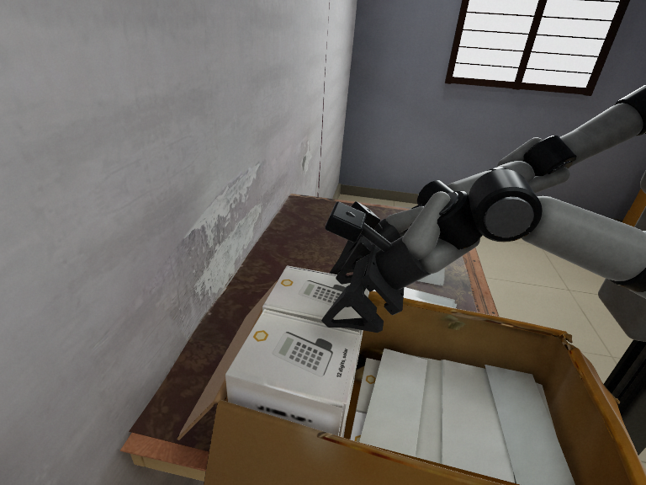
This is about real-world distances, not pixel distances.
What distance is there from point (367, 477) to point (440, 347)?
1.137ft

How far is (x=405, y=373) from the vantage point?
661mm

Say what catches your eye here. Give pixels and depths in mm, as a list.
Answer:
- white insert (512, 390): 634 mm

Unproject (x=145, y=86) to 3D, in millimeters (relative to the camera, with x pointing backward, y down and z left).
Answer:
(-567, -241, 275)

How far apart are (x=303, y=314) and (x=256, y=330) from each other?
0.250 ft

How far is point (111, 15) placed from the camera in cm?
48.0

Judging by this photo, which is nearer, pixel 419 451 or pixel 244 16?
pixel 419 451

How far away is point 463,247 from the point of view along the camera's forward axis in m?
0.434

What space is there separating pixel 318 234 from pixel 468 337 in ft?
2.453

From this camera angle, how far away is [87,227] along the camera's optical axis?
49.6cm

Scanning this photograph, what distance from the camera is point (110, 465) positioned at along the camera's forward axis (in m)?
0.636

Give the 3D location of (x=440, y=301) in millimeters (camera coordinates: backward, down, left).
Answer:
(-1036, 165, -331)

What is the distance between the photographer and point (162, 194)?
66.0cm

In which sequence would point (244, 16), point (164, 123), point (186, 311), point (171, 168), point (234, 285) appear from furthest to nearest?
point (234, 285), point (244, 16), point (186, 311), point (171, 168), point (164, 123)

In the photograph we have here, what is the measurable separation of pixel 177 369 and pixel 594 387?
29.45 inches

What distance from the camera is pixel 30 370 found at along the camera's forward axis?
0.443 m

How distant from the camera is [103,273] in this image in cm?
54.1

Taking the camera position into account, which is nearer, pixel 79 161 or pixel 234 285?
pixel 79 161
